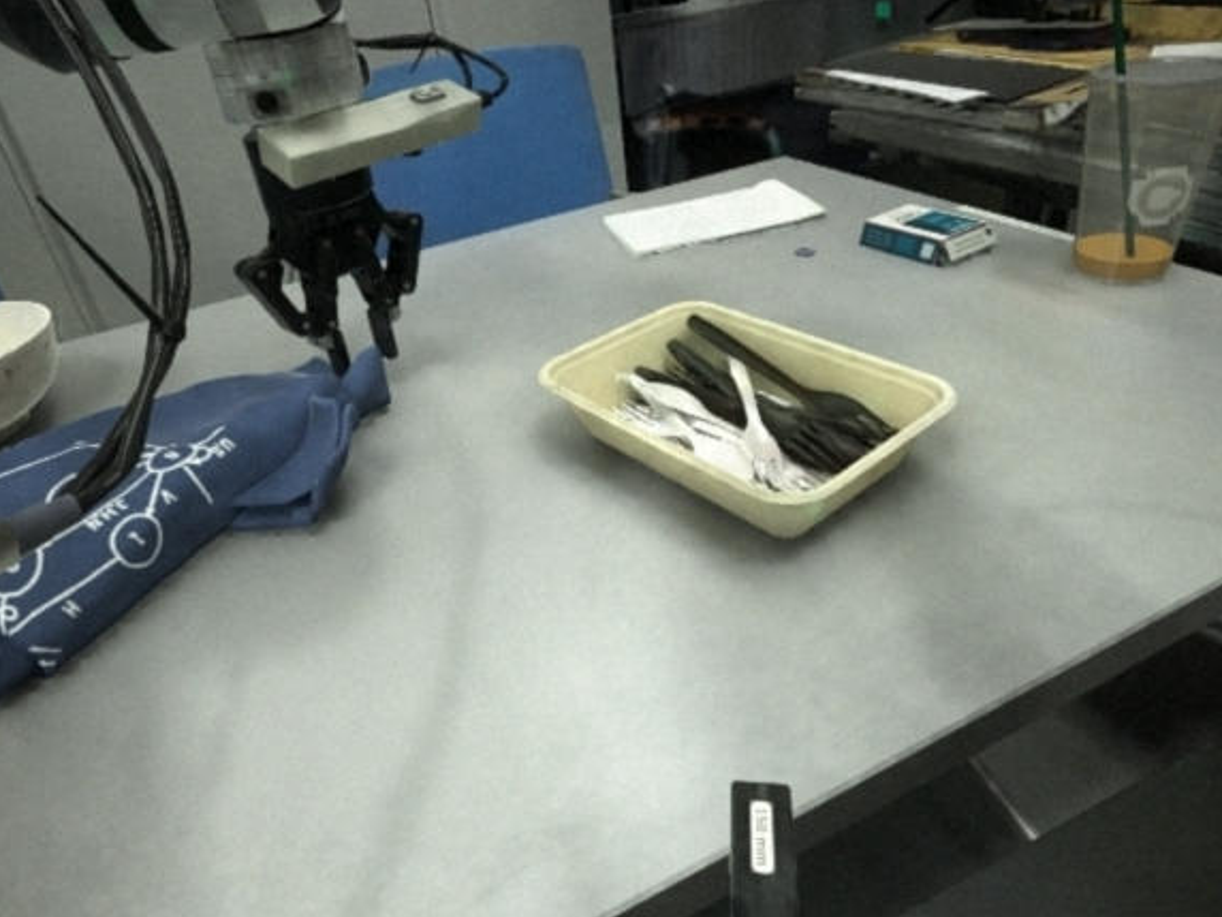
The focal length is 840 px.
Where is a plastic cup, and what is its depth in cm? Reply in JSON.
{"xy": [1146, 161], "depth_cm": 60.7}
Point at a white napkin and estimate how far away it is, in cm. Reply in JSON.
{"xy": [753, 214], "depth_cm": 89.5}
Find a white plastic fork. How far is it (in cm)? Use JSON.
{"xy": [753, 439], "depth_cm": 49.6}
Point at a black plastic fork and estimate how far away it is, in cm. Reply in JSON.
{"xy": [782, 422], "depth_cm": 49.8}
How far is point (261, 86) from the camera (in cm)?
49.1
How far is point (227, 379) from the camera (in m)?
0.603
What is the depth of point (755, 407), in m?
0.512
